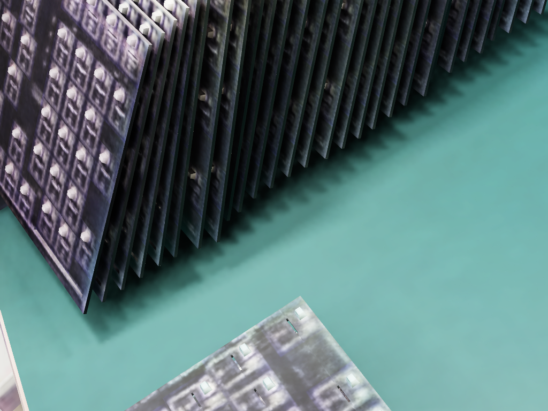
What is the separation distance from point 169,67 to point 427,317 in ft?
0.475

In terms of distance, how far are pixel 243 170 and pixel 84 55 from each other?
8.3cm

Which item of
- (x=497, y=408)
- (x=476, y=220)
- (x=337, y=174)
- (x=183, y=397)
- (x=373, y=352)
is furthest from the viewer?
(x=337, y=174)

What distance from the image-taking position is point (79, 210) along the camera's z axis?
536 mm

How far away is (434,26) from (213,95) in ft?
0.370

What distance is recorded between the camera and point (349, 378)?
0.427 metres

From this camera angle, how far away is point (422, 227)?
0.549 m

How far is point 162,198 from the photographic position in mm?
533

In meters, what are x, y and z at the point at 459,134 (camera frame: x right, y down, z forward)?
(0.085, -0.033, 0.582)

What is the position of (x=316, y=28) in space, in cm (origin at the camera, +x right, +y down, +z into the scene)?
(1.7, -7.4, 52.7)

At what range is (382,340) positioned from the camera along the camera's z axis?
0.513 m

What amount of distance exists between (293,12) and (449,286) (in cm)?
13.0

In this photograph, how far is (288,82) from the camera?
53.4cm

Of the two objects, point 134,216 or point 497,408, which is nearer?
point 497,408

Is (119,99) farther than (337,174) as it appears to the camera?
No

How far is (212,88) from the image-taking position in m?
0.511

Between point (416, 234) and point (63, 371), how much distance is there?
0.163 m

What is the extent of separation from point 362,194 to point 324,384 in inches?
6.19

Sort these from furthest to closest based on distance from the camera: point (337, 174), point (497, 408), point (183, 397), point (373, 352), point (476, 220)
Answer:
point (337, 174) > point (476, 220) > point (373, 352) > point (497, 408) > point (183, 397)

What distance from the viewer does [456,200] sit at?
55.5 centimetres

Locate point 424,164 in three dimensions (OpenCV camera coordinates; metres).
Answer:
(0.068, -0.019, 0.575)

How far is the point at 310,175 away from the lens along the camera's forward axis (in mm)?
589

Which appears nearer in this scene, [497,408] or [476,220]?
[497,408]
